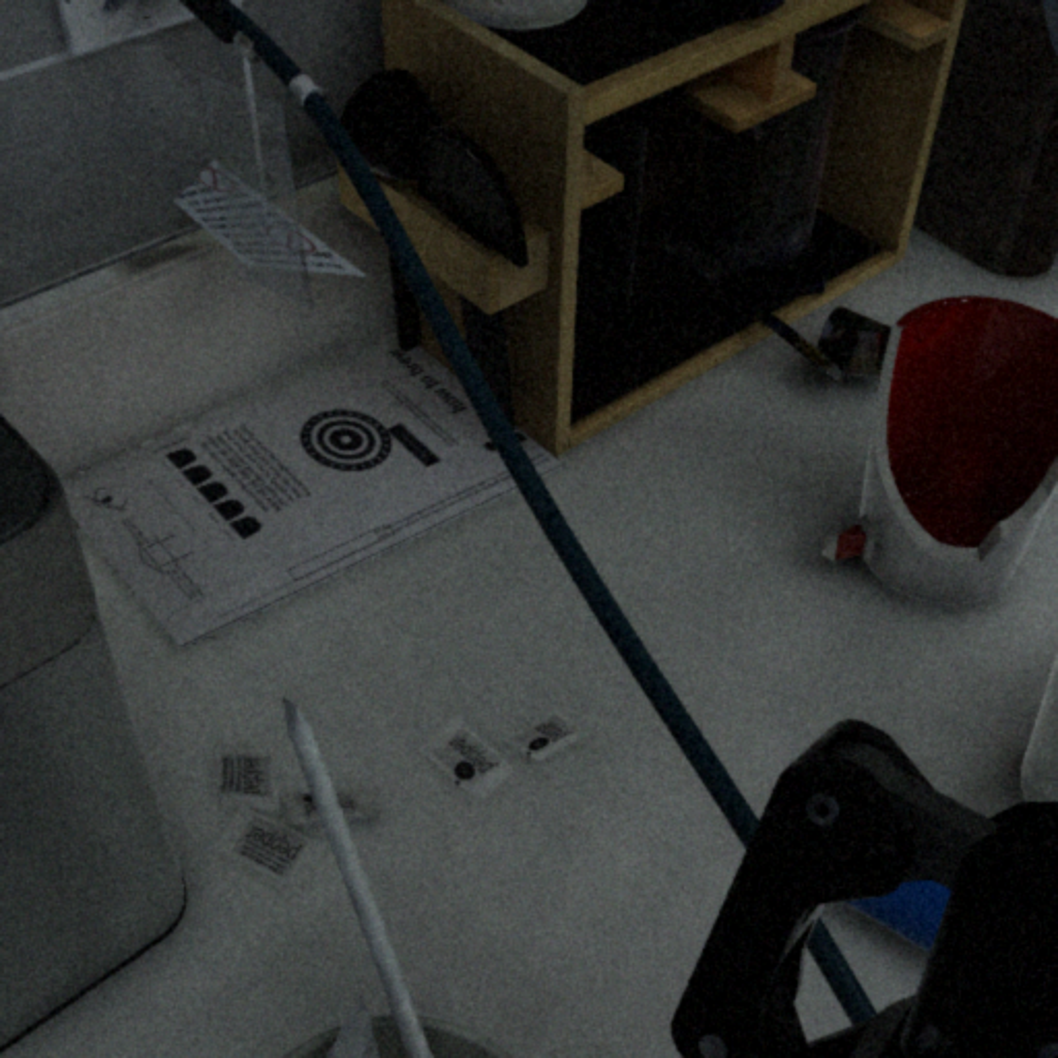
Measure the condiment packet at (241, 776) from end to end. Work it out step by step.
Real size ≈ 2.3 cm
Opposite edges: (217, 775), (274, 778)
Apparent size = √((274 - 217)² + (778 - 775)²) = 57 px
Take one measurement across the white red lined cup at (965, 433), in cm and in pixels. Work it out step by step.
Real size ≈ 13.4 cm
Opposite edges: (914, 596), (1008, 299)
Apparent size = √((1008 - 914)² + (596 - 299)²) = 312 px
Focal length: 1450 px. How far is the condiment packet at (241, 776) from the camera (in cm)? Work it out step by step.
Depth = focal length × real size / apparent size = 1450 × 2.3 / 57 = 58.5 cm
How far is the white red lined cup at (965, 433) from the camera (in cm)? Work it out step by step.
Depth = focal length × real size / apparent size = 1450 × 13.4 / 312 = 62.3 cm
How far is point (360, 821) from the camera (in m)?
0.56
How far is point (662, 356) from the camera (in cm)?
75.1
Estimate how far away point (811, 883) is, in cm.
22.4
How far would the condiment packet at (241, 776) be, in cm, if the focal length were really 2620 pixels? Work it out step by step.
Depth = focal length × real size / apparent size = 2620 × 2.3 / 57 = 105.7 cm
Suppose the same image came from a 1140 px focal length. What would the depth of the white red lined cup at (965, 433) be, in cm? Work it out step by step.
Depth = focal length × real size / apparent size = 1140 × 13.4 / 312 = 49.0 cm
